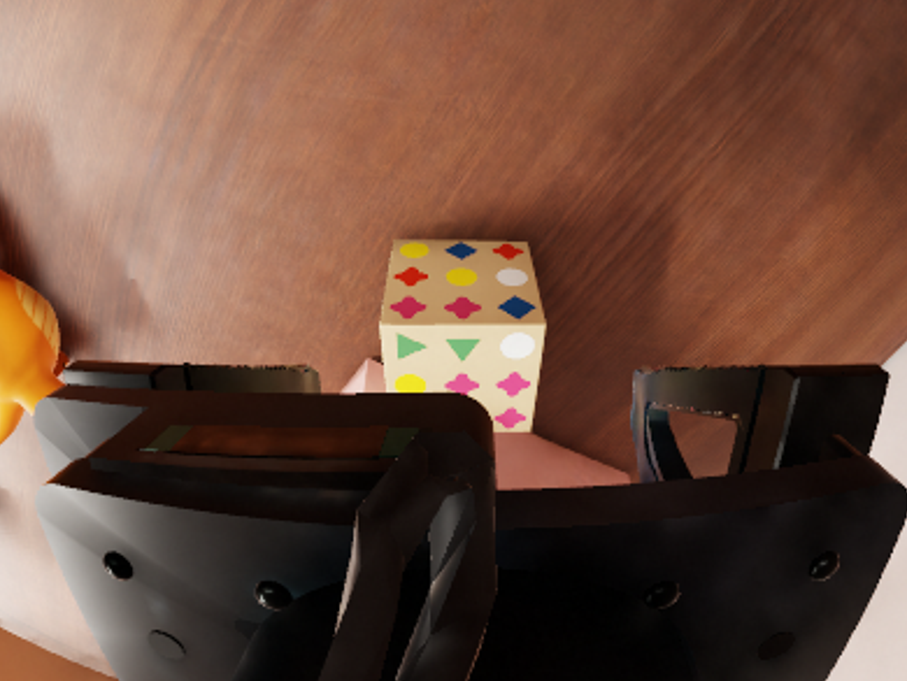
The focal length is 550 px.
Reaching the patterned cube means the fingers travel 0.4 cm to the left, 0.4 cm up and 3.5 cm forward.
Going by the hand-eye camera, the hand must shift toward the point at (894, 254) up.
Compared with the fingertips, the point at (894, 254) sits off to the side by 22.6 cm to the right.
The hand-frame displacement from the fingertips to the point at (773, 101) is 12.0 cm to the right, 9.2 cm up and 6.8 cm forward.
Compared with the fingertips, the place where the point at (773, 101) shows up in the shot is higher.
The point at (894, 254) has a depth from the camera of 24.5 cm.
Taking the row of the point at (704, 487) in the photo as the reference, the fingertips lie above it.
